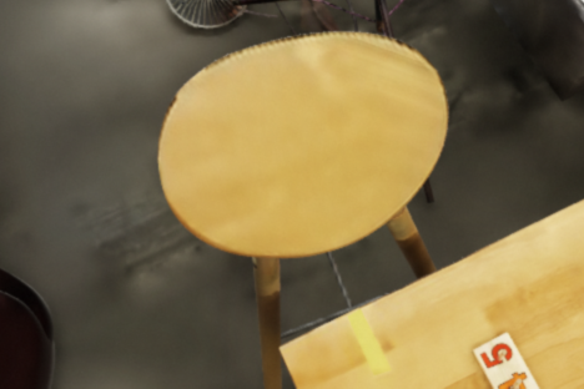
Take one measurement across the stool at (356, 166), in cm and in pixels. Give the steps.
Actual size ~ 37.2 cm
Edges: (209, 244), (447, 120)
Apparent size = sqrt((447 - 209)**2 + (244 - 120)**2) = 268 px
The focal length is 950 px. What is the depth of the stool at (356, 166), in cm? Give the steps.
Depth = focal length * actual size / apparent size = 950 * 37.2 / 268 = 131.9 cm
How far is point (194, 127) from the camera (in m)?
1.364
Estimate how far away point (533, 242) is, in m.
1.339
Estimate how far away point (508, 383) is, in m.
1.261
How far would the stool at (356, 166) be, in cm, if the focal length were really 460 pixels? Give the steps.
Depth = focal length * actual size / apparent size = 460 * 37.2 / 268 = 63.9 cm
